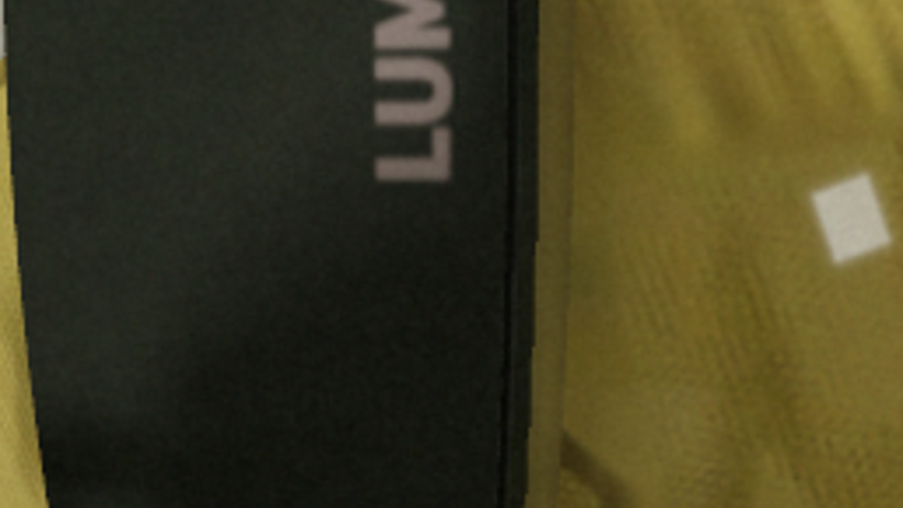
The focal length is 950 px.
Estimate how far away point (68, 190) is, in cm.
8.8
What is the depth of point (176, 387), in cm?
9.0
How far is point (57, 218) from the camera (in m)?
0.089
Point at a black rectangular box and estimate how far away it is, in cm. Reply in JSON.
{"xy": [225, 352], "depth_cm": 8.9}
